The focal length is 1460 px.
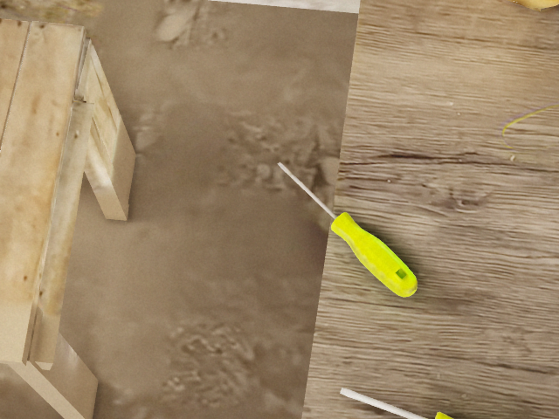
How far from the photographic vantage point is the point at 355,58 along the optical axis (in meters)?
1.236

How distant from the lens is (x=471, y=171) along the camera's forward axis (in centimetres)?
119.8

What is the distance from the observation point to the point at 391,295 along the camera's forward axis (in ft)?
3.833

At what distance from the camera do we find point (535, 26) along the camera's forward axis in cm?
123.7

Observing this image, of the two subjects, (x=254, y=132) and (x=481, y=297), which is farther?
(x=254, y=132)

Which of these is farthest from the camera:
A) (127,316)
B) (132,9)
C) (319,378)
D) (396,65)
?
(132,9)

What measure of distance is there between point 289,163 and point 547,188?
0.859 metres

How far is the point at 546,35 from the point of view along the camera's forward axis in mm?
1234

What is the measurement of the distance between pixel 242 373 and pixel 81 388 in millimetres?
222

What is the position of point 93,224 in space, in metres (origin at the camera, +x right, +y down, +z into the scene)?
(-0.256, 0.021, 2.010)

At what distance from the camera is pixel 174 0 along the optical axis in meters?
2.116

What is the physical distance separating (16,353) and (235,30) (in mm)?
725

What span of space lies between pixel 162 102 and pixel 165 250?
22.1cm

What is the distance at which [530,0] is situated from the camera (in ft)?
4.027

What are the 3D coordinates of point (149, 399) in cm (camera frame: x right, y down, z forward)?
(-17.1, 25.1, 192.6)

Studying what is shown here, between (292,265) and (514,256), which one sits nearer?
(514,256)

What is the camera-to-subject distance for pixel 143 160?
6.684 feet

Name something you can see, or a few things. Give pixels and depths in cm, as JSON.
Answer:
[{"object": "neon yellow screwdriver", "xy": [352, 235], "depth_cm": 116.6}]
